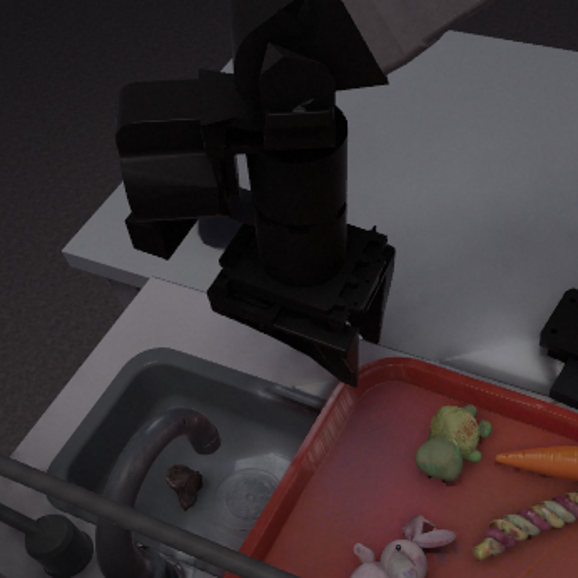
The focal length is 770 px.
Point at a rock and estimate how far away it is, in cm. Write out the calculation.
Position in the image: (177, 476)
Edges: (175, 464), (196, 499)
Apparent size = sqrt((196 - 175)^2 + (499 - 464)^2) = 41 px
Real size: about 3.8 cm
Distance from the camera = focal length * real size / apparent size = 770 * 3.8 / 41 = 71.4 cm
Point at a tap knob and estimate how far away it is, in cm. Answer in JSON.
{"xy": [67, 560], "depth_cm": 59.8}
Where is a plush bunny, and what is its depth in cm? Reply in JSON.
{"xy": [410, 575], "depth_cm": 55.0}
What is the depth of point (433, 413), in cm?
66.6
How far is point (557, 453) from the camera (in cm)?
60.7
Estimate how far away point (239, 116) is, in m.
0.389
